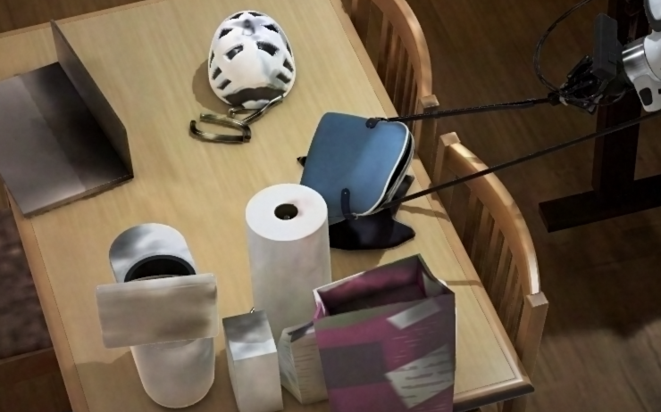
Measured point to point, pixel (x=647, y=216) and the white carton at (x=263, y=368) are 1.71 m apart.
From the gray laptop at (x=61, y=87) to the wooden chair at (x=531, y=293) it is 1.14 m.
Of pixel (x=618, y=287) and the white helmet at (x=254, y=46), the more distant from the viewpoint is pixel (x=618, y=287).
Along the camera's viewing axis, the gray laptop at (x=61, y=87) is 4.49 m out.
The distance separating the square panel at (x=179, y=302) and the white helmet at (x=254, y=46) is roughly 0.95 m.
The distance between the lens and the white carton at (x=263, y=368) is 3.80 m.
